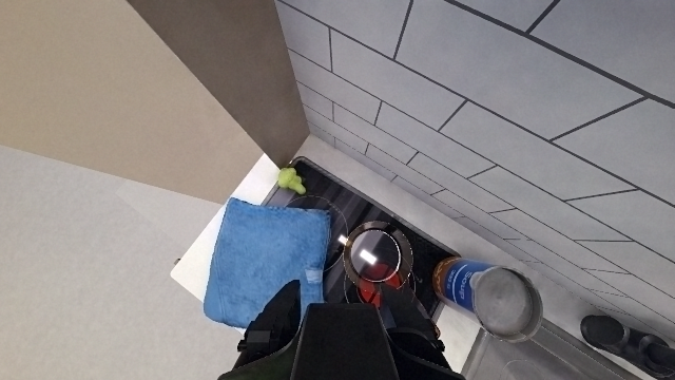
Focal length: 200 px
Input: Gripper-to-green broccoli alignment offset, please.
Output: 6.6 cm left / 8.2 cm up.
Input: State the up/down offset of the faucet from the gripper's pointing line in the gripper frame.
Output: 8.7 cm down.
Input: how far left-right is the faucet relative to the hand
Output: 31.2 cm right.
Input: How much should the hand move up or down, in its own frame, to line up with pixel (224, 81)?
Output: 15.0 cm up.
